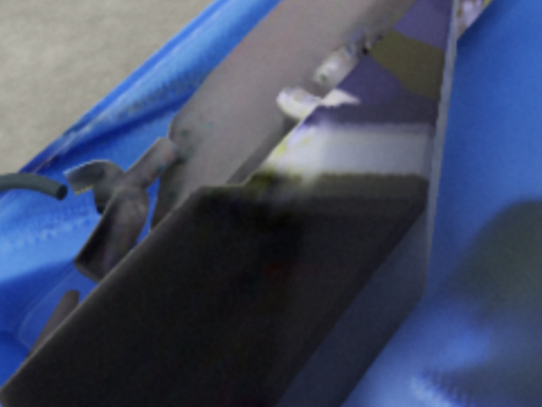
- The black cable located at <28, 183> — depth in inches? Tell me briefly.
- I'd estimate 7.6 inches.
- depth check: point <248, 230> vs point <491, 97>, which is farther
Tell me briefly.
- The farther one is point <491, 97>.
- How far is point <466, 185> from where the picture was taken in inches? Tell me briefly.
- 8.5 inches from the camera.
- Give an estimate of the distance between the black cable located at <28, 183> and point <21, 70>. In inches, please. Tell me briefly.
- Around 48.1 inches.
- From where this photo was taken, how far away is point <163, 376> in inches? Tell me briefly.
- Point <163, 376> sits about 6.0 inches away.
- What's the depth to point <21, 70> in inches? Tell me briefly.
- Close to 52.7 inches.
